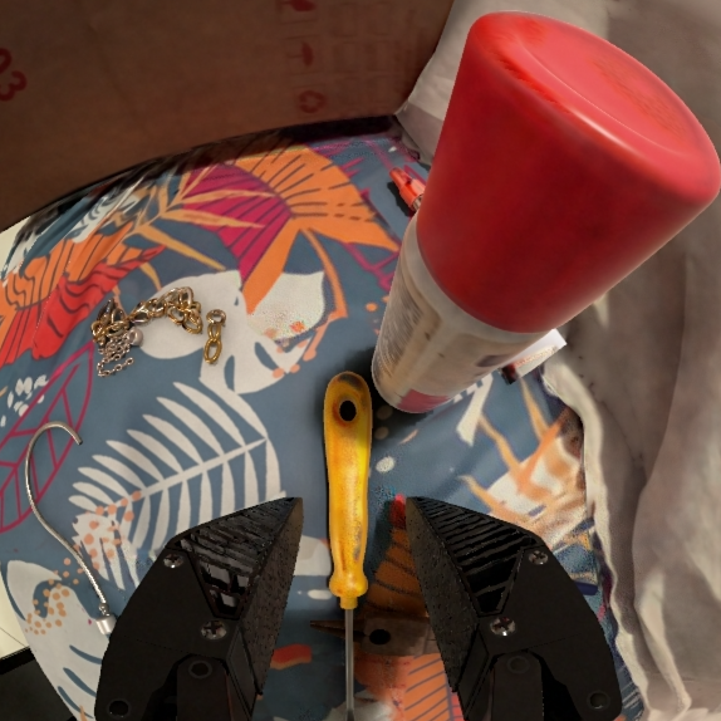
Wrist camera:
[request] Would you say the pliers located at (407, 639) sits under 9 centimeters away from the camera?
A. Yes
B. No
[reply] B. No
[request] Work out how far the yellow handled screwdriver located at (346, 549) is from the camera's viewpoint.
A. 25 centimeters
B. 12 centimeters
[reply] B. 12 centimeters
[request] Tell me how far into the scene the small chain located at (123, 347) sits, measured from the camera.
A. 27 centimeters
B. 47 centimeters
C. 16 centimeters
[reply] C. 16 centimeters
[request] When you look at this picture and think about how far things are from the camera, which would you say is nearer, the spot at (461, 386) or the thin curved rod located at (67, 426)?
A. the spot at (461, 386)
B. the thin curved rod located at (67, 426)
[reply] A. the spot at (461, 386)
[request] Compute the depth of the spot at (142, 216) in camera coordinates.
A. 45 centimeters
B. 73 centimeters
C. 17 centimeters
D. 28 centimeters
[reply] C. 17 centimeters
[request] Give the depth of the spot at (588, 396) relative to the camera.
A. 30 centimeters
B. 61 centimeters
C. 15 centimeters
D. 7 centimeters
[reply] C. 15 centimeters
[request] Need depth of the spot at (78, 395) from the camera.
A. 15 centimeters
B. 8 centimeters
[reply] A. 15 centimeters
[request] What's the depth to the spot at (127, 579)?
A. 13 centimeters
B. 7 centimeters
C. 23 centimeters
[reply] A. 13 centimeters
